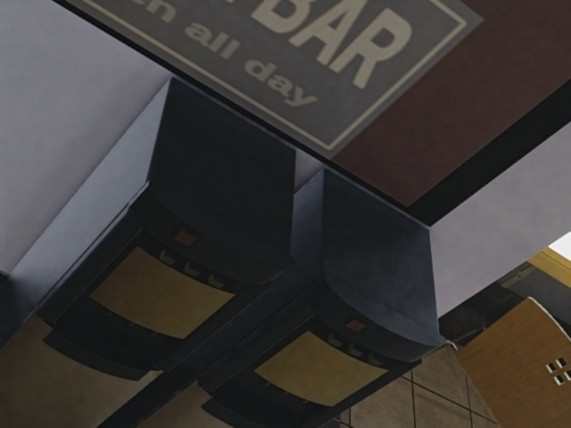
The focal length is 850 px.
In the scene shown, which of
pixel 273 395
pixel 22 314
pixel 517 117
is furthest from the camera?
pixel 273 395

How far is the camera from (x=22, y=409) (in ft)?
6.035

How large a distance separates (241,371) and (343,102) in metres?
0.604

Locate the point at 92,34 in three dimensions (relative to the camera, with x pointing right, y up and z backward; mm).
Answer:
(-356, 332, -1563)

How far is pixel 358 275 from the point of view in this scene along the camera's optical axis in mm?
1618

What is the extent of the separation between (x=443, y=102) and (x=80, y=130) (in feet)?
2.401

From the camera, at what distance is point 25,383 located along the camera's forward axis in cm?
177.2

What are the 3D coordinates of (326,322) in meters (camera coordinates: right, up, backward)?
(0.077, -0.201, -1.574)

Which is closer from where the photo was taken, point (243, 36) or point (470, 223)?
point (243, 36)

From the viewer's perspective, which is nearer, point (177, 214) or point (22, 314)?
point (177, 214)

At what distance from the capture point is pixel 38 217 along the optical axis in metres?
1.929

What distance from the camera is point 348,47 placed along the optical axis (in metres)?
1.519

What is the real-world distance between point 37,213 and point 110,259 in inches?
19.78

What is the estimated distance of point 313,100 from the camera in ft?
5.279

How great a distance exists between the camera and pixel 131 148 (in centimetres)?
160.2

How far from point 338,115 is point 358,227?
9.20 inches

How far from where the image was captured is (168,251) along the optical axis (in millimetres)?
1450

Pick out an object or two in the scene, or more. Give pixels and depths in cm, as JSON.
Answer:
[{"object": "black beverage dispenser", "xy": [186, 167], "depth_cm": 148.2}]
